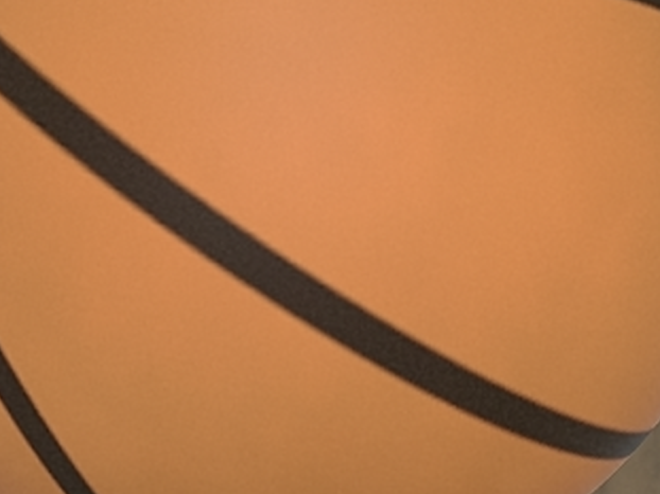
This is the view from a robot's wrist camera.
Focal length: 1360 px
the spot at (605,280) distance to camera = 13.0cm
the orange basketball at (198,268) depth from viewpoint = 12.0cm
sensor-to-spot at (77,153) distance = 12.0cm
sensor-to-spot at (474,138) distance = 12.0cm
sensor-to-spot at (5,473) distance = 13.9cm
